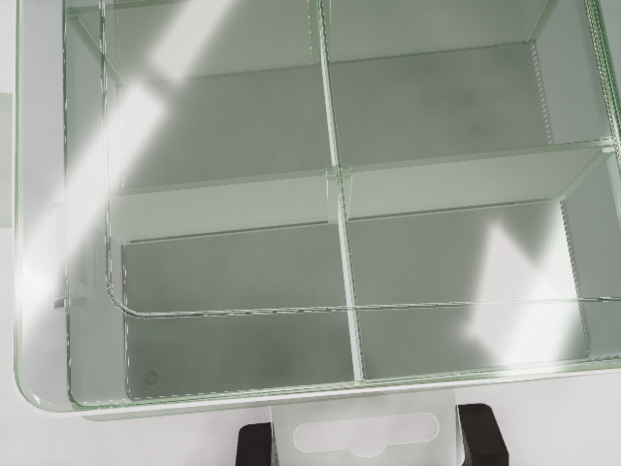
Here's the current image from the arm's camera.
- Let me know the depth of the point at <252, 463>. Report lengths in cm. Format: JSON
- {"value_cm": 15.6}
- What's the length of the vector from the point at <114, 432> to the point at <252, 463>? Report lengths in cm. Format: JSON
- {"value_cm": 6.0}
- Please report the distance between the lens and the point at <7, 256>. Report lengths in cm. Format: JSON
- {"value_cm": 21.3}
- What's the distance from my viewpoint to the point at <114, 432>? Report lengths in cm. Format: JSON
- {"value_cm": 20.0}
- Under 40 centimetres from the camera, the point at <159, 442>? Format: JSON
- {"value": true}
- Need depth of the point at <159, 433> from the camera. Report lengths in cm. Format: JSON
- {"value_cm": 19.9}
